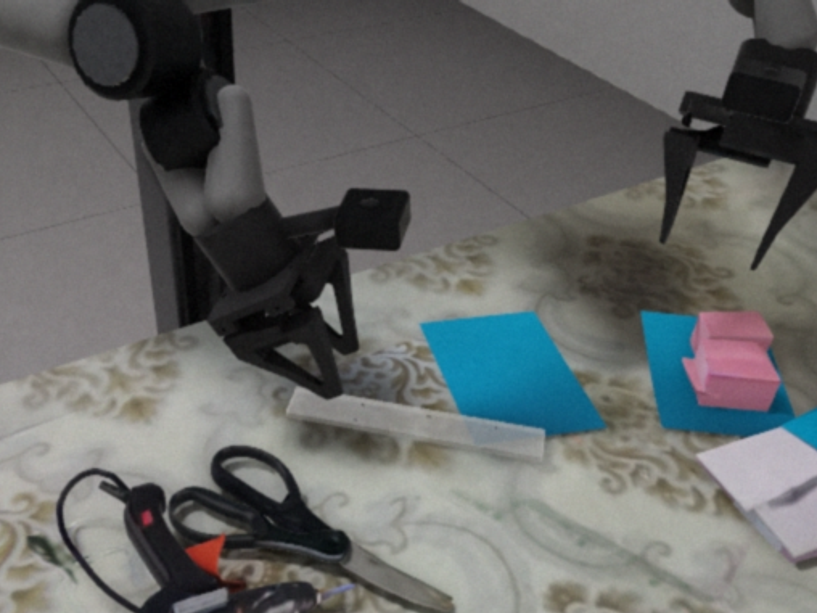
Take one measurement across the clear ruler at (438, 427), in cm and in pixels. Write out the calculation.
True size ~ 19.1 cm
Edge pixels: (289, 401), (543, 446)
Size in pixels = sqrt((543 - 289)**2 + (446 - 401)**2) = 258 px
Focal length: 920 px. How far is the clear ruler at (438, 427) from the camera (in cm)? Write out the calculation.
Distance from the camera = focal length * true size / size in pixels = 920 * 19.1 / 258 = 68.1 cm
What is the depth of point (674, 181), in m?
0.649
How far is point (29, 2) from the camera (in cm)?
56.2
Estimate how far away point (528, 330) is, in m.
0.780
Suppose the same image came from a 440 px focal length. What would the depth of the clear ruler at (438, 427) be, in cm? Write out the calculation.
Distance from the camera = focal length * true size / size in pixels = 440 * 19.1 / 258 = 32.6 cm
